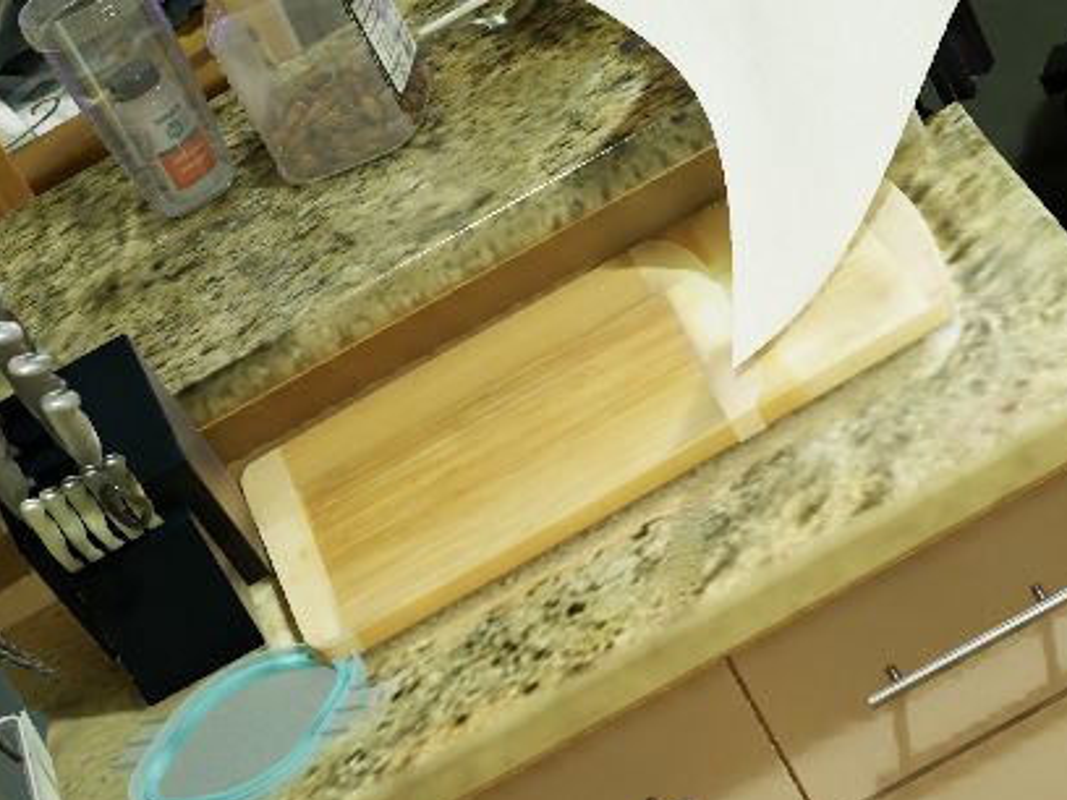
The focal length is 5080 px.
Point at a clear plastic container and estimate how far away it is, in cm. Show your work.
Location: (168, 105)
Endpoints: (89, 124), (185, 52)
Span in pixels = sqrt((185 - 89)^2 + (124 - 52)^2) = 120 px
Real span: about 8.8 cm
Distance = focal length * real span / span in pixels = 5080 * 8.8 / 120 = 372.5 cm
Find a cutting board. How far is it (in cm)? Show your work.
Location: (602, 383)
Endpoints: (277, 573), (919, 214)
Span in pixels = sqrt((919 - 277)^2 + (573 - 214)^2) = 736 px
Real span: about 49.2 cm
Distance = focal length * real span / span in pixels = 5080 * 49.2 / 736 = 339.6 cm
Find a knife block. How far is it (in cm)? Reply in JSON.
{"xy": [155, 600], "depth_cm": 334.5}
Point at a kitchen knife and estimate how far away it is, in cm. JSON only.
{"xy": [64, 401], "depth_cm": 321.6}
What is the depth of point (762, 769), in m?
3.229
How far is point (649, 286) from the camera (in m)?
3.502
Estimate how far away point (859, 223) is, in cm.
339.6
